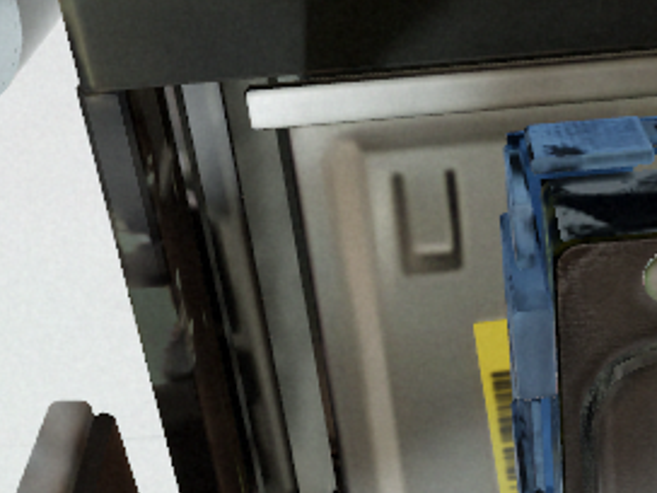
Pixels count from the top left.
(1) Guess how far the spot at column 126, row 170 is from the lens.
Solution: approximately 19.0 cm
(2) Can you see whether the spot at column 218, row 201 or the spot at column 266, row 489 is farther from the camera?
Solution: the spot at column 266, row 489
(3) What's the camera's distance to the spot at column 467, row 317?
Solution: approximately 20.5 cm
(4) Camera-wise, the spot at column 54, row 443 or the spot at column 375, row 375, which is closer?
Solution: the spot at column 54, row 443
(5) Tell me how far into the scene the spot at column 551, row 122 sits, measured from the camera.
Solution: approximately 18.5 cm
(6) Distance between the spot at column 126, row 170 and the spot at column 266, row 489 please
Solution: approximately 7.5 cm
